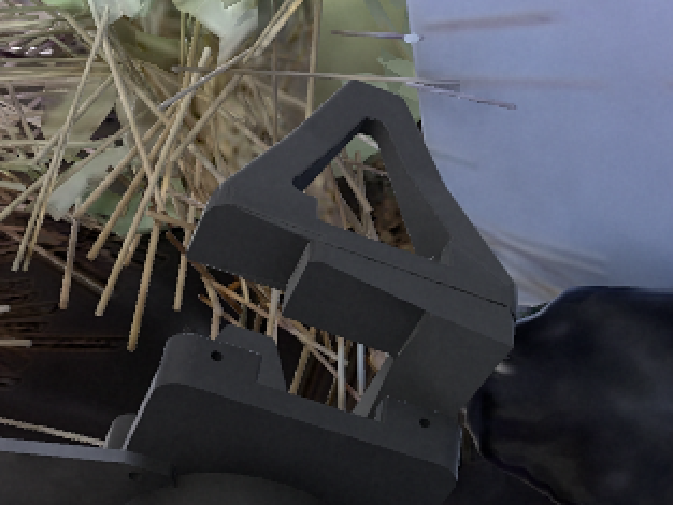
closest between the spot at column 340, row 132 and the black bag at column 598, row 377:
The spot at column 340, row 132
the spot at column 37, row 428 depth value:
749 mm
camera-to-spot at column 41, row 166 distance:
839 mm
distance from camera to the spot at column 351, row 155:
783 mm
